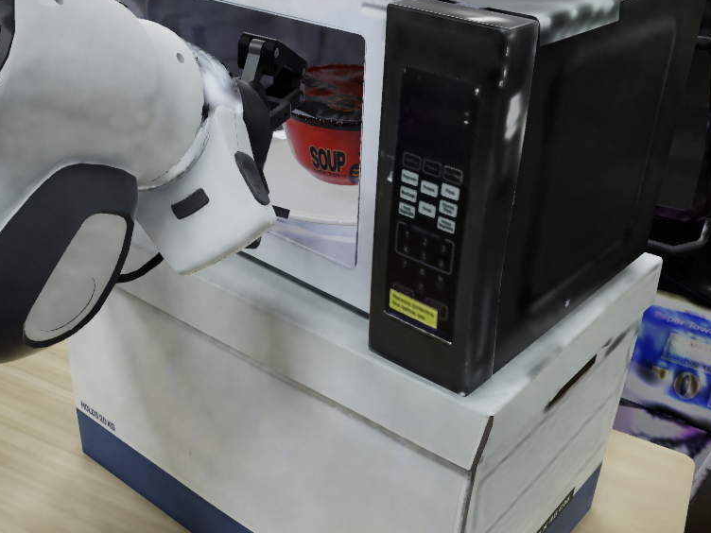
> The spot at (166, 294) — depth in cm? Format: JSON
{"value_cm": 70.5}
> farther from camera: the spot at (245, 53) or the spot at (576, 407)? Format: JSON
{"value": "spot at (576, 407)"}
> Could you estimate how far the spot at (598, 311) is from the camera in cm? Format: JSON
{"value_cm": 65.9}
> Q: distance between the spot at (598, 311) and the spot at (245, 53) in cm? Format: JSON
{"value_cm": 35.0}
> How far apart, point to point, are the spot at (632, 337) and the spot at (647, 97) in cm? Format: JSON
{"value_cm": 27.8}
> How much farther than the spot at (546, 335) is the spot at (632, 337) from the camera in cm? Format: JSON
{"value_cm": 17.1}
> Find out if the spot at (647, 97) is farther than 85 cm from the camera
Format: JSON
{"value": false}
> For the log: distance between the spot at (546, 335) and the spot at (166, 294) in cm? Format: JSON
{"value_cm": 32.6}
